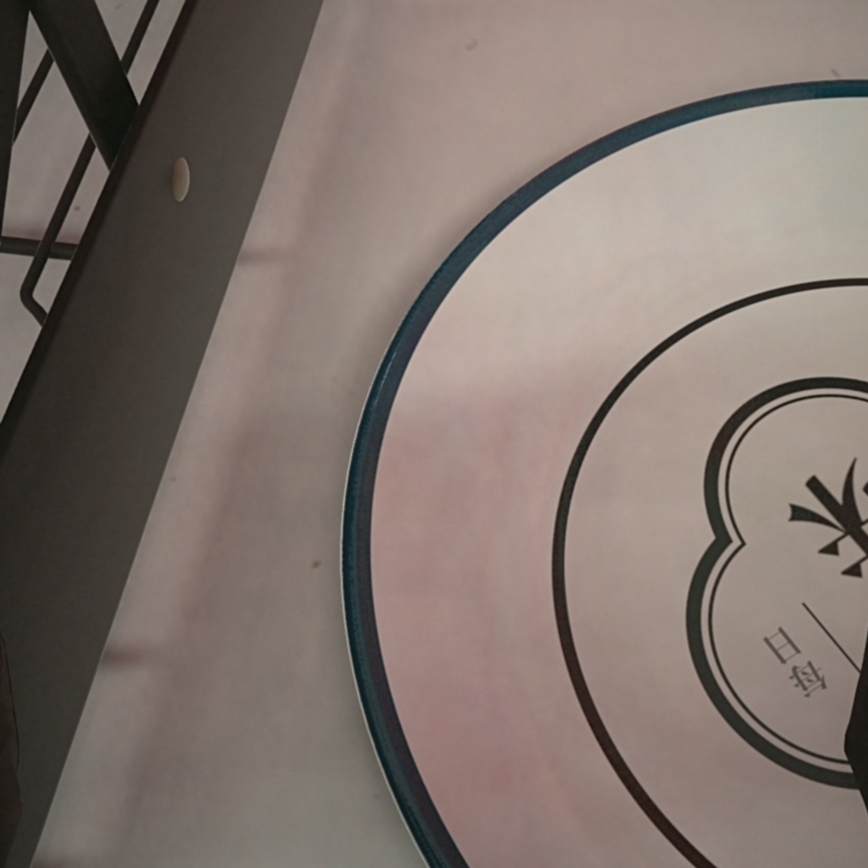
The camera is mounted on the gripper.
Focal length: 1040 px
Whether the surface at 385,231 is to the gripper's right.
No.
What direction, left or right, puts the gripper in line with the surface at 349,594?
Left.
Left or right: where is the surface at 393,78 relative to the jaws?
Left.
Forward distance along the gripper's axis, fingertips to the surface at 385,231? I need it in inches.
Approx. 6.4 inches.
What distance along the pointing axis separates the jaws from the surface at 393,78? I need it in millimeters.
Approx. 198 millimeters.
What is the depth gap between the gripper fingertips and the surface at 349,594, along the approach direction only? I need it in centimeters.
Approx. 7.3 centimeters.
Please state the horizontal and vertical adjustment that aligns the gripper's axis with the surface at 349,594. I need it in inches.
Left 0.6 inches and down 1.2 inches.
